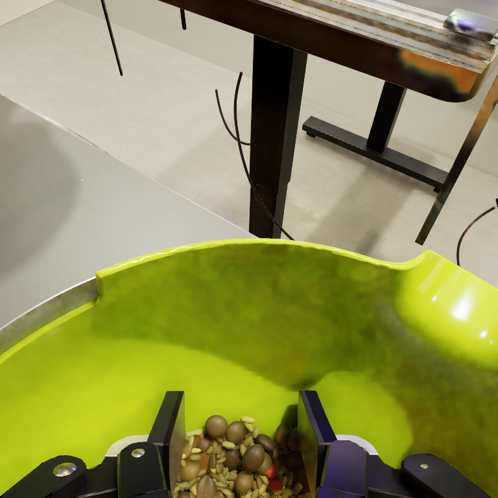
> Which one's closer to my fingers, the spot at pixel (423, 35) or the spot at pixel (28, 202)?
The spot at pixel (28, 202).
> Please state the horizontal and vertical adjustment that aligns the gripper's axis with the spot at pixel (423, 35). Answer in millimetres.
Move the gripper 155 mm right and 222 mm up.
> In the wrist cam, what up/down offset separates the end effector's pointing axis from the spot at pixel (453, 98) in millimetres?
Jog 173 mm up.
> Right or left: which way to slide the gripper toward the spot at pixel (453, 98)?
From what I can see, right.
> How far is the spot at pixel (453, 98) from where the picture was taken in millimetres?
Close to 375 mm.
